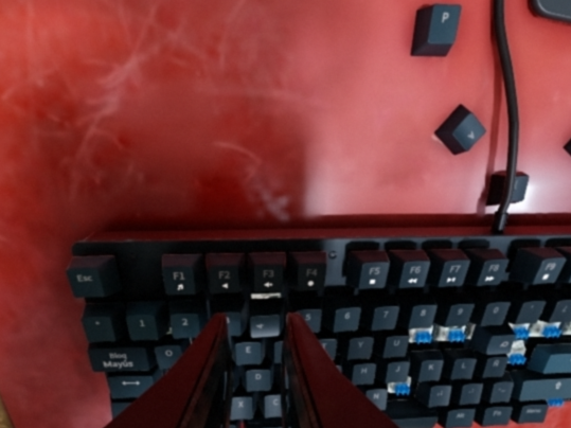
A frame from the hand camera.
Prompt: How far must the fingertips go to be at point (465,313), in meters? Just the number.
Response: 0.119

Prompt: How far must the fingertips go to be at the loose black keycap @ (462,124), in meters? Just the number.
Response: 0.143

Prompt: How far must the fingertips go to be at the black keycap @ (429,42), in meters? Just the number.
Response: 0.145

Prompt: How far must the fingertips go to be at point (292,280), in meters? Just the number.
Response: 0.051

